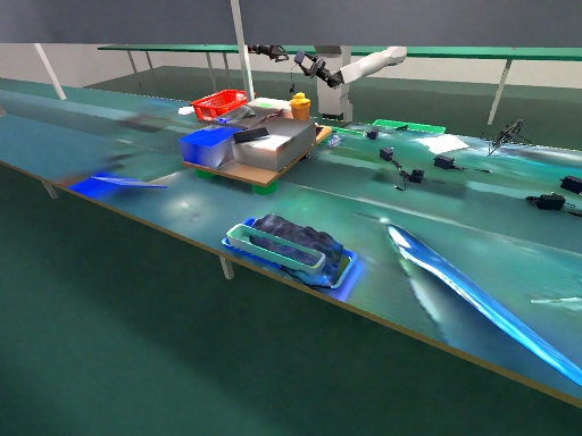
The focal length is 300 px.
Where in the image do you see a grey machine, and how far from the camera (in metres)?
(279, 153), 1.130 metres

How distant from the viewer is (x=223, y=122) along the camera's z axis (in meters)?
1.331

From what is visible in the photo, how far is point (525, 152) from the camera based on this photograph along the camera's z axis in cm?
132.0

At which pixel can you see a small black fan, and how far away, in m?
(509, 135), 1.252 m

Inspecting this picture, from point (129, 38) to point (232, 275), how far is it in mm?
1563

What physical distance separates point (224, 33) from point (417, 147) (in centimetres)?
108.0

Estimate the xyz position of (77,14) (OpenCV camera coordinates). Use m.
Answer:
(-1.365, -1.307, 1.950)

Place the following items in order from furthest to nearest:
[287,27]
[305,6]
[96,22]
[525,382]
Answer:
[96,22]
[287,27]
[305,6]
[525,382]

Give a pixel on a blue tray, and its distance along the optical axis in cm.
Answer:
(330, 281), 79.4 cm

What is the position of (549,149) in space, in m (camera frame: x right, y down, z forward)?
(1.129, -0.300, 1.330)

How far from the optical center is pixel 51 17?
2.109 meters

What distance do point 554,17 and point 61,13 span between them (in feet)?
8.774

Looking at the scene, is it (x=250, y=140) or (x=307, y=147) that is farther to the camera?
(x=307, y=147)

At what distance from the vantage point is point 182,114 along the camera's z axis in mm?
2100

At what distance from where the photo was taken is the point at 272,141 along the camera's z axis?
1173 mm

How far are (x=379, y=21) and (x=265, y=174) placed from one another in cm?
70.0

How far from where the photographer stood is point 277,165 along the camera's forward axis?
3.749ft

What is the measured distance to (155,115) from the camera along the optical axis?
6.994ft

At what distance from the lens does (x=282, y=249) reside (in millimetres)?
885

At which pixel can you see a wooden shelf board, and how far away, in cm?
(235,170), 120.8 cm

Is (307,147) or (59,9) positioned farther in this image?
(59,9)
